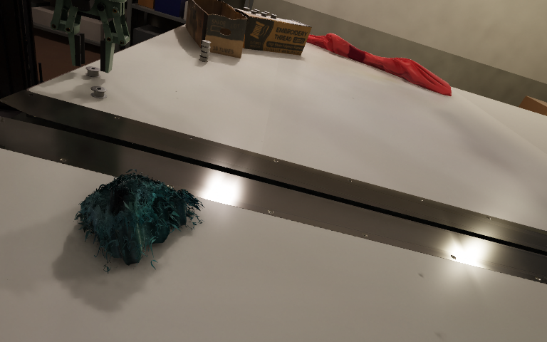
Judging by eye, the red cloth seen at (348, 50) is 1449 mm from the camera.
A string stretched from the red cloth seen at (348, 50) to pixel (526, 182) would measure 953 mm.
In terms of distance to the camera, between pixel (371, 95) and pixel (217, 66) the larger belongs to pixel (371, 95).
In camera coordinates, pixel (526, 182) has a depth of 708 mm.
Pixel (419, 120) is at a depth of 900 mm.
Pixel (323, 85) lies at a distance from pixel (308, 110) of about 256 mm.
The range from the camera to pixel (323, 85) is 935 mm.
The Euclidean distance from pixel (419, 120) to pixel (376, 190) measures 507 mm.
